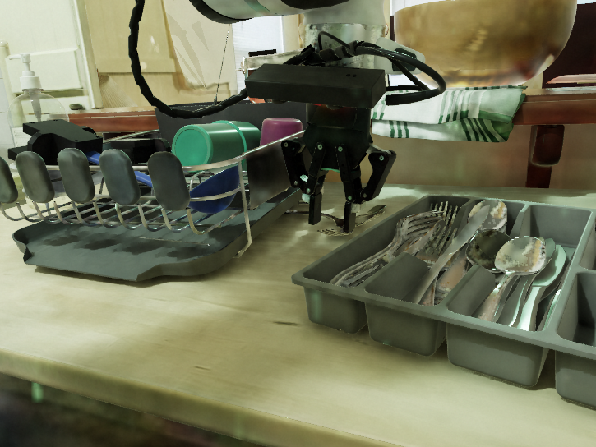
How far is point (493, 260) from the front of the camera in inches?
17.56

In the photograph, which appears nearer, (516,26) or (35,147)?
(35,147)

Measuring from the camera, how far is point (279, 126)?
647 mm

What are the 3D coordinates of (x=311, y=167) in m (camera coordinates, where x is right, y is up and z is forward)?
(0.016, 0.066, 0.537)

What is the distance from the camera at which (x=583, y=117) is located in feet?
2.03

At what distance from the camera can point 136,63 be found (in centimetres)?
46.7

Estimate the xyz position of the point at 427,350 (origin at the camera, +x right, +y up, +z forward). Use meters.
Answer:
(0.090, -0.089, 0.321)

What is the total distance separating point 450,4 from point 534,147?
24.1cm

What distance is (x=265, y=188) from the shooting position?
543mm

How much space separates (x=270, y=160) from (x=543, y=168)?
0.48m

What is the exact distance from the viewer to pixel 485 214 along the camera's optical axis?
1.652ft

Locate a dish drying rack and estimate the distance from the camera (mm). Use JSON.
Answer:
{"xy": [102, 232], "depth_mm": 623}

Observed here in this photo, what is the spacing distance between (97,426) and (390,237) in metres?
0.34

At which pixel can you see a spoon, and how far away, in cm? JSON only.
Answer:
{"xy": [528, 254], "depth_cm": 43.2}

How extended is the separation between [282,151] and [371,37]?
6.59 inches

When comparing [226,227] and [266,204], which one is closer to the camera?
[226,227]

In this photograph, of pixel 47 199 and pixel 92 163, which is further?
pixel 92 163

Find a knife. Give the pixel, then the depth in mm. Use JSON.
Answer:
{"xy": [482, 215], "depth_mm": 506}

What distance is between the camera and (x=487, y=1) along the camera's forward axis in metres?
0.64

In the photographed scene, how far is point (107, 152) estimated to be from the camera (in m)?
0.45
